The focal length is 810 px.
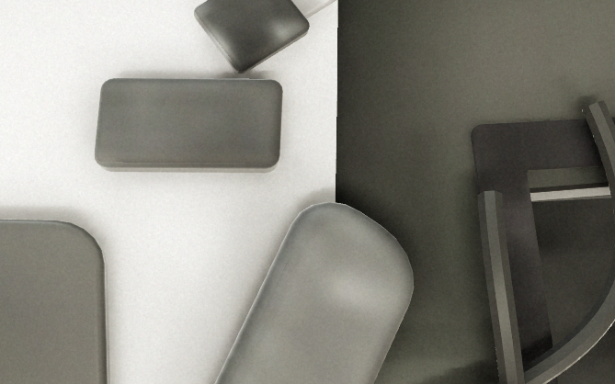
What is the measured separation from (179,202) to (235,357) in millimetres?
42

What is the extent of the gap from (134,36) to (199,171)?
4.1 cm

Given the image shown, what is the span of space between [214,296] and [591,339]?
9.1 cm

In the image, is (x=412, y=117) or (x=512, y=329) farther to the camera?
(x=412, y=117)

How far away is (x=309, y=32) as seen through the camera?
0.698 ft

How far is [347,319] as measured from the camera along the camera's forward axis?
18.9cm

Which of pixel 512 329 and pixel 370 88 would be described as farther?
pixel 370 88

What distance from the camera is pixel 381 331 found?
189 millimetres

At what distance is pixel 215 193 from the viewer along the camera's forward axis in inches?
8.08

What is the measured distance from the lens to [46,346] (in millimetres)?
185

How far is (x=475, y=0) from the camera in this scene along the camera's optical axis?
0.723ft

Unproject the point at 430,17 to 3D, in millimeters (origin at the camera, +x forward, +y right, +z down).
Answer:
(219, 33, -46)

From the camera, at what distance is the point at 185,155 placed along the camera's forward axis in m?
0.19

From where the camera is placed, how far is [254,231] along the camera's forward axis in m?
0.20

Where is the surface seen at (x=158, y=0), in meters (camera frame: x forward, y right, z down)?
(0.210, -0.039, -0.050)

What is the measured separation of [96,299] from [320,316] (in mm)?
52
